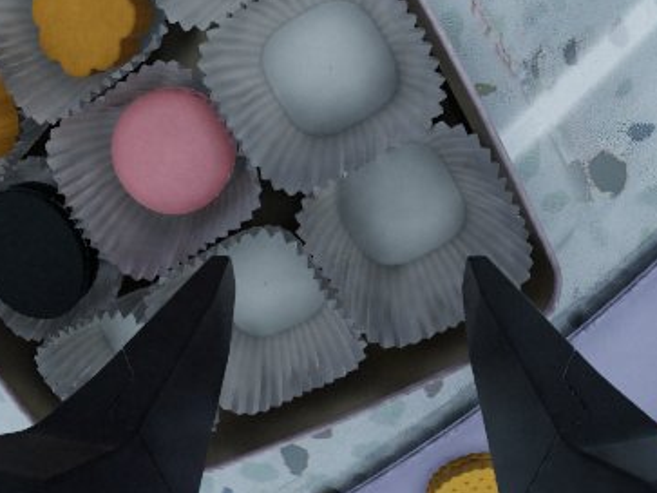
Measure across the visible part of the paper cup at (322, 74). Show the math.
Real span ≈ 6.0 cm
Edge pixels: (235, 129), (416, 16)
Span in pixels = √((416 − 235)² + (129 − 16)²) = 213 px
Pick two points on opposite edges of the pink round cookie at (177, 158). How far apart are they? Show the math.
Real span ≈ 4.1 cm
Edge pixels: (137, 99), (208, 204)
Span in pixels = √((208 − 137)² + (204 − 99)²) = 127 px
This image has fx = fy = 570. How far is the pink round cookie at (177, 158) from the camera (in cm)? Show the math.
Distance = focal length × real span ÷ span in pixels = 570 × 4.1 ÷ 127 = 18.4 cm
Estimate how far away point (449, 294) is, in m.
0.182
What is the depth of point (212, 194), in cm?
18.1
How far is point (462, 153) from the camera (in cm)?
17.5
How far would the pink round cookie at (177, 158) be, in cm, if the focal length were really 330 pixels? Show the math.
Distance = focal length × real span ÷ span in pixels = 330 × 4.1 ÷ 127 = 10.7 cm
